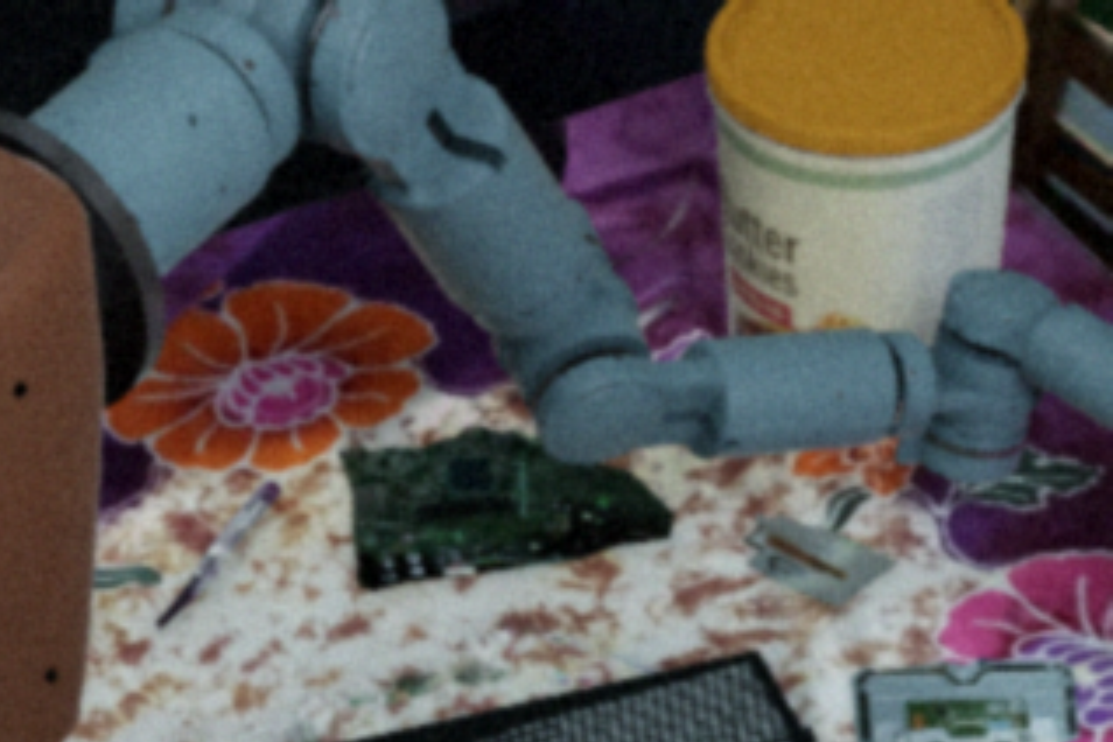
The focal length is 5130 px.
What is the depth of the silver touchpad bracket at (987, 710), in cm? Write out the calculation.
Physical size ≈ 12.1 cm
Edge pixels: (854, 710), (1077, 710)
Size in the image = 1077 - 854 = 223 px
Distance from the camera = focal length * physical size / size in the image = 5130 * 12.1 / 223 = 278.4 cm
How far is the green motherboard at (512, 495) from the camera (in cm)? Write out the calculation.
Physical size ≈ 16.7 cm
Edge pixels: (354, 519), (636, 477)
Size in the image = sqrt((636 - 354)^2 + (519 - 477)^2) = 285 px
Distance from the camera = focal length * physical size / size in the image = 5130 * 16.7 / 285 = 300.6 cm
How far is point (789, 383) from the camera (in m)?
2.781
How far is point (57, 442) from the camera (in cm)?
239.9
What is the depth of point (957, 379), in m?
2.832
